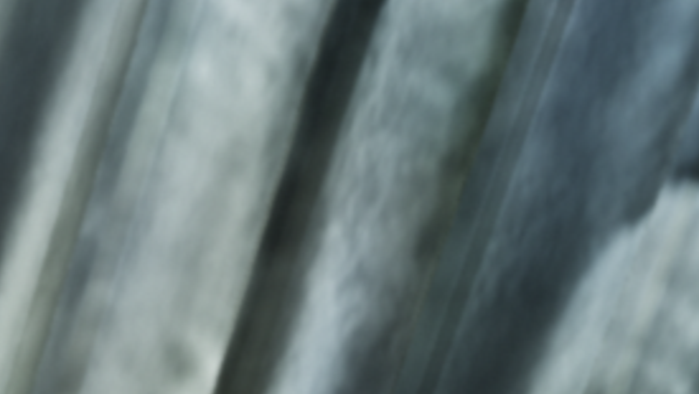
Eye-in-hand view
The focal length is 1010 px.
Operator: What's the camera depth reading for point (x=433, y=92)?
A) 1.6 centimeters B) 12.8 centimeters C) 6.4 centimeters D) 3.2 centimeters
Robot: B
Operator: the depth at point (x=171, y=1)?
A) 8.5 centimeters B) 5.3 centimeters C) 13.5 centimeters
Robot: C
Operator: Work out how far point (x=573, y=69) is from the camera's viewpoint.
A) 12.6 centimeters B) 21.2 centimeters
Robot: A
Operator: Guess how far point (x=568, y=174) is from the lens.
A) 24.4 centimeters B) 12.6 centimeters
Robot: B
